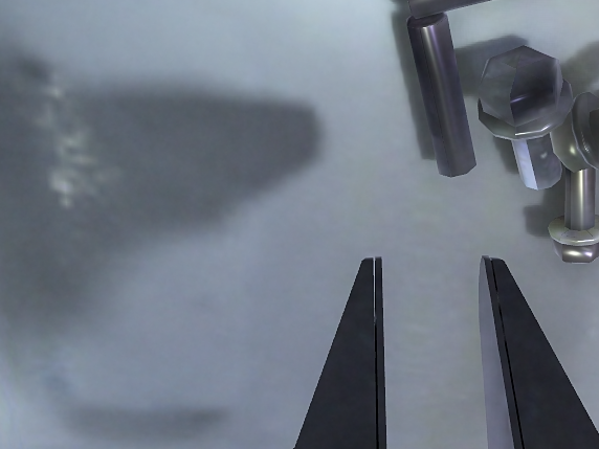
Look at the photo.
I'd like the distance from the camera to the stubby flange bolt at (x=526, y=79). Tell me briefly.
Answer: About 13 centimetres.
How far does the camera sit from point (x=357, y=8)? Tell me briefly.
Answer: 14 centimetres, roughly.
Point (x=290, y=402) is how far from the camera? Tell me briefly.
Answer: About 17 centimetres.
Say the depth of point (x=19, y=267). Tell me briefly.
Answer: The depth is 16 centimetres.
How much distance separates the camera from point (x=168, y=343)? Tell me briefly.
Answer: Looks like 16 centimetres.
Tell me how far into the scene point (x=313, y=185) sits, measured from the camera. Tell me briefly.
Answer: Point (x=313, y=185) sits about 15 centimetres away.
